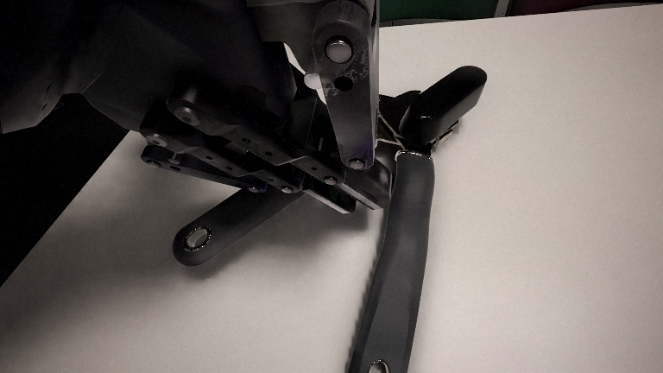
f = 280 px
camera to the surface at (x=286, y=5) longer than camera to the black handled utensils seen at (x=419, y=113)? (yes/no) No
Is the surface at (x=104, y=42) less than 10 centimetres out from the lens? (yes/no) Yes
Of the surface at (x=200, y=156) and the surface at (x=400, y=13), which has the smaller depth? surface at (x=200, y=156)
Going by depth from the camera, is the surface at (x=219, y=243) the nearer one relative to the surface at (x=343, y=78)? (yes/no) No
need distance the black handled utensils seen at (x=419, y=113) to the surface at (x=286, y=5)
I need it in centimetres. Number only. 11.3
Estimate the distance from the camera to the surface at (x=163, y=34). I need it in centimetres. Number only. 6.3
